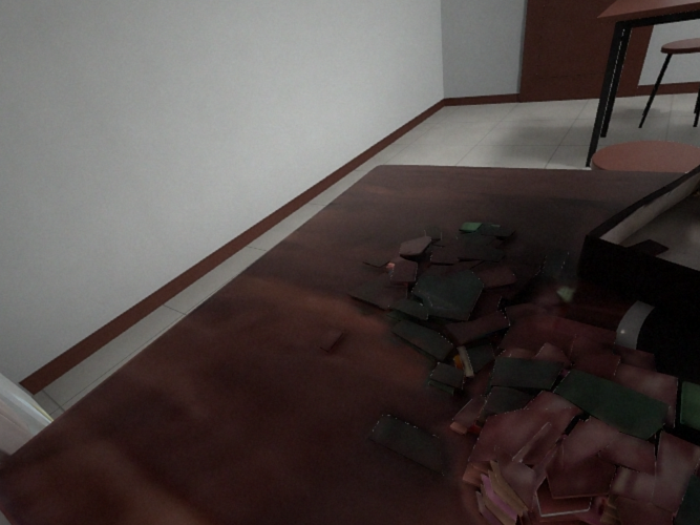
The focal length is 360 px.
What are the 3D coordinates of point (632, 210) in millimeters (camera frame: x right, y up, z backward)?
(295, 47, -365)

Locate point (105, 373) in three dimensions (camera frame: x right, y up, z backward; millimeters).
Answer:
(-1033, -503, -1549)

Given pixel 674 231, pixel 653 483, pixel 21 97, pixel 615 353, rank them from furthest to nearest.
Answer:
1. pixel 21 97
2. pixel 674 231
3. pixel 615 353
4. pixel 653 483

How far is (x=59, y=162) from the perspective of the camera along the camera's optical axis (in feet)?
5.098

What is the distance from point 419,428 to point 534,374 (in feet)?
0.307

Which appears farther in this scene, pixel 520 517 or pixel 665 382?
pixel 665 382

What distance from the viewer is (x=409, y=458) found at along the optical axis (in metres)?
0.228

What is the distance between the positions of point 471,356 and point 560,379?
6.9cm

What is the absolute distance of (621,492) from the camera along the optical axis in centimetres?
16.7

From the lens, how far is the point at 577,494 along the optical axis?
0.569 ft

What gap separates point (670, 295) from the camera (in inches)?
11.20

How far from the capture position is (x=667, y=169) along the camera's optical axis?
1.091 meters

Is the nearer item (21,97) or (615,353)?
(615,353)

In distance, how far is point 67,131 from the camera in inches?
61.78

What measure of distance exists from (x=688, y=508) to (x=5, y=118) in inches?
77.21

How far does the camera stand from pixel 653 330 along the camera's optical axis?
0.279 metres

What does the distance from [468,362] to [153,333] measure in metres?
1.783
